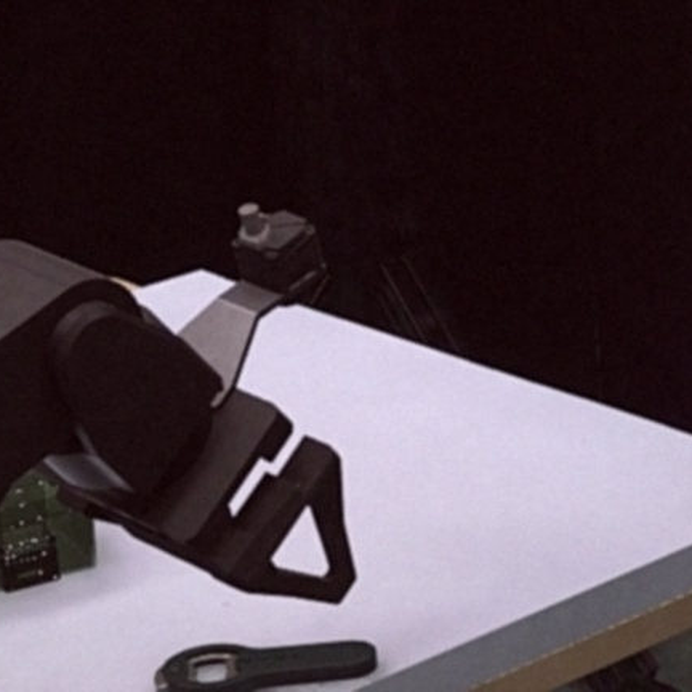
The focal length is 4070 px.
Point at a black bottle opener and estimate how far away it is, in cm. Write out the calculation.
Location: (317, 667)
Edge pixels: (157, 669), (378, 664)
Apparent size = sqrt((378 - 157)^2 + (669 - 664)^2) = 221 px
Actual size ≈ 9.7 cm
Distance from the camera = focal length * actual size / apparent size = 4070 * 9.7 / 221 = 178.6 cm
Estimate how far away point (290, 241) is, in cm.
162.1
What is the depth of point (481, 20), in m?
3.314
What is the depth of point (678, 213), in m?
3.285
